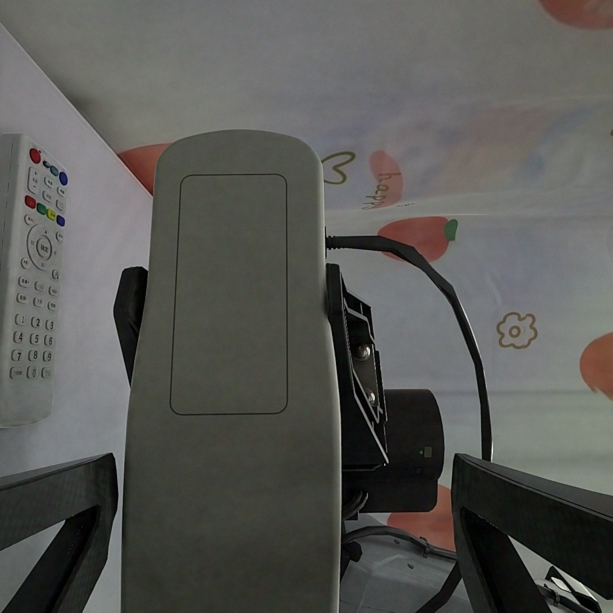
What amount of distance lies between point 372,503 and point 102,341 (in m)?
0.28

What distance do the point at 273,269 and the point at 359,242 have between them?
11.7cm

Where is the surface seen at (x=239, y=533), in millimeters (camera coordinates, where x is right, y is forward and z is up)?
(-15, 87, -50)

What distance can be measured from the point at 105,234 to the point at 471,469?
0.39 m

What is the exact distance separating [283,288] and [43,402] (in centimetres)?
23.8

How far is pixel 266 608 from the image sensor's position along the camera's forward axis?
8.4cm

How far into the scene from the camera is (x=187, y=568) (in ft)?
0.28

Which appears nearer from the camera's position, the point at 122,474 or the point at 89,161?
the point at 89,161

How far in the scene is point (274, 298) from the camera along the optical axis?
0.10m

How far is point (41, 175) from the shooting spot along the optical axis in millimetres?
260

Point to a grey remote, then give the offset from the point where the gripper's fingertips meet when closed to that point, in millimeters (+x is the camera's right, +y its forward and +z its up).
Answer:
(213, 509), offset (-14, -4, -4)

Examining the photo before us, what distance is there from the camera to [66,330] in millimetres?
318

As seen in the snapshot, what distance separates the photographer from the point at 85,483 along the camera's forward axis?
0.257 ft

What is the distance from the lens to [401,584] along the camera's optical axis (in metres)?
0.24

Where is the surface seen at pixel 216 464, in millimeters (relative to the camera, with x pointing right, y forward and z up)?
(-20, 89, -35)

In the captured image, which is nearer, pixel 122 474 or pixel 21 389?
pixel 21 389

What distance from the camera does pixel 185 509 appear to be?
87 mm

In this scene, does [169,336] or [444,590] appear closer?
[169,336]
